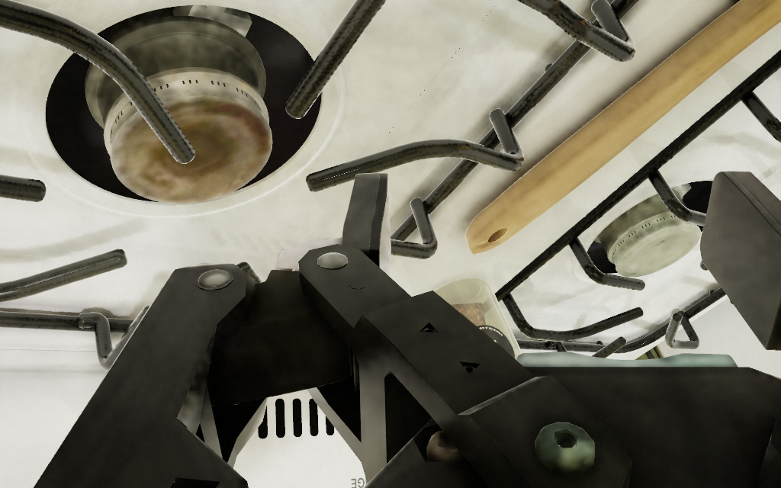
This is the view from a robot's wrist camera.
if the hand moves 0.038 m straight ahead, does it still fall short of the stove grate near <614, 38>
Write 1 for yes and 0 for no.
1
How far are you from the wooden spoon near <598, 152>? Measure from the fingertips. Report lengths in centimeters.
My estimate: 16.0 cm.
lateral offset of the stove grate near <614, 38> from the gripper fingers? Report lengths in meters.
About 0.037 m right, I think.
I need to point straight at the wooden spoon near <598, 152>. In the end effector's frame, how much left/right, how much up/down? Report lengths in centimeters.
Shift 5.2 cm right and 4.4 cm down.
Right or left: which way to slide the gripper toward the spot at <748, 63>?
Right, that's it.
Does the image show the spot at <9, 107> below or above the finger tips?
In the image, the spot at <9, 107> is above the finger tips.
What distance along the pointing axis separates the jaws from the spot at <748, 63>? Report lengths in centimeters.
17.1 cm more.
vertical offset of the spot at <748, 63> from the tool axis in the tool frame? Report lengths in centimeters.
The gripper should go 1.1 cm down.
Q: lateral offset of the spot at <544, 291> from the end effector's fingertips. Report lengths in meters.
Should be 0.067 m right.
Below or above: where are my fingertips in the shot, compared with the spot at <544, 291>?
The fingertips appear above the spot at <544, 291> in the shot.
